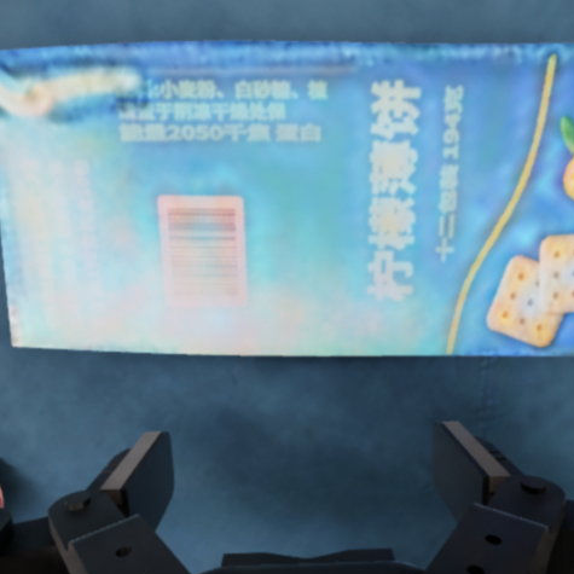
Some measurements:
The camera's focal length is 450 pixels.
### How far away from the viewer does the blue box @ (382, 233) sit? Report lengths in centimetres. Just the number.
15.0

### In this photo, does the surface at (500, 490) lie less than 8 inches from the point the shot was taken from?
yes

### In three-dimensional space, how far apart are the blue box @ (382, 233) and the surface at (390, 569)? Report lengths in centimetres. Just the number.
10.3

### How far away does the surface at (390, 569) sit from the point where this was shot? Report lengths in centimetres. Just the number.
7.1

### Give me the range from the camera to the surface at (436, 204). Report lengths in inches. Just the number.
5.9

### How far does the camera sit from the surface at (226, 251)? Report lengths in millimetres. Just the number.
151

